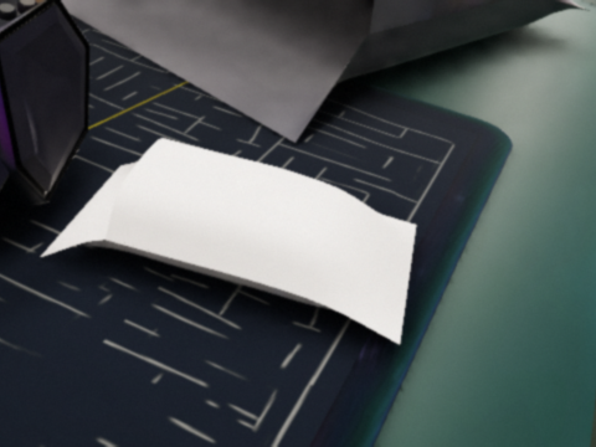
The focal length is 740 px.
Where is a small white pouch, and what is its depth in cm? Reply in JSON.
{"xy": [350, 243], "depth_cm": 27.4}
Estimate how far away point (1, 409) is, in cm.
22.0
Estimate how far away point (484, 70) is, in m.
0.532
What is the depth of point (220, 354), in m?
0.253
